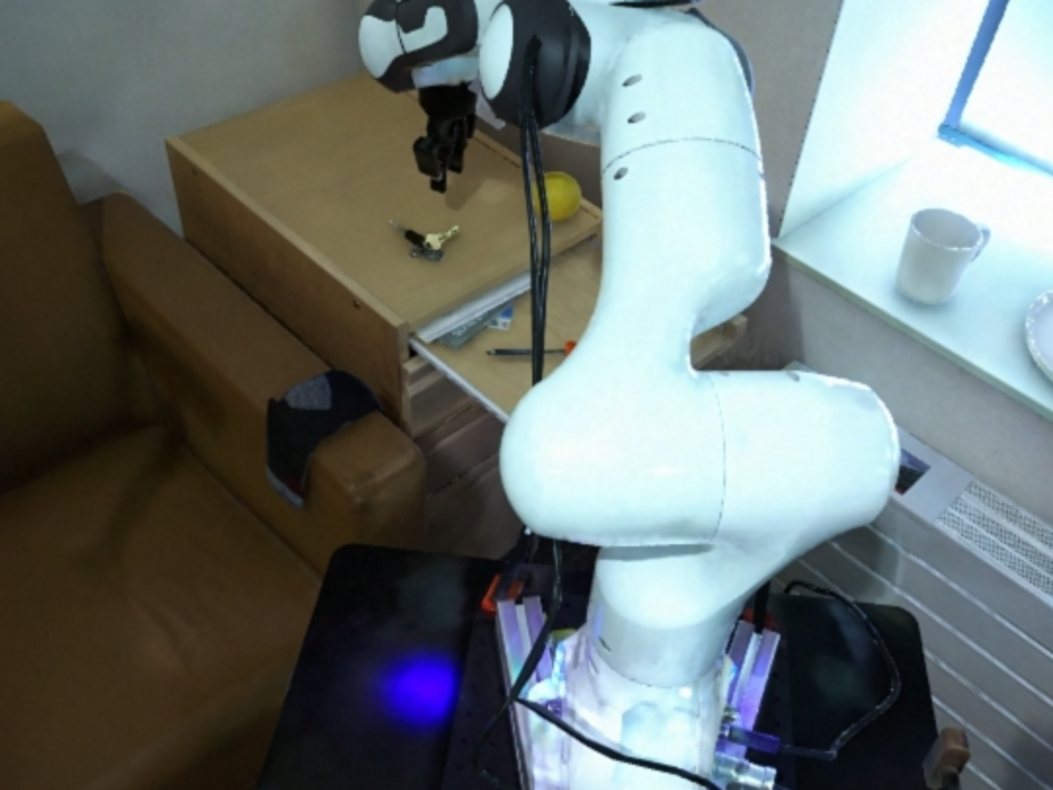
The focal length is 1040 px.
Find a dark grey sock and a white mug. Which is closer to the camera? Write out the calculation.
Dark grey sock: pixel (320, 406), depth ~ 121.0 cm
White mug: pixel (935, 274), depth ~ 133.8 cm
Compare the depths: 121.0 < 133.8
Closer to the camera: dark grey sock
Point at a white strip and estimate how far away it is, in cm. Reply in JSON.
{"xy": [476, 305], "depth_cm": 139.9}
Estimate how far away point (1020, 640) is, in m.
1.32
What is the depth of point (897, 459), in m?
0.65
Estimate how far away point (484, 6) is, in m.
0.93
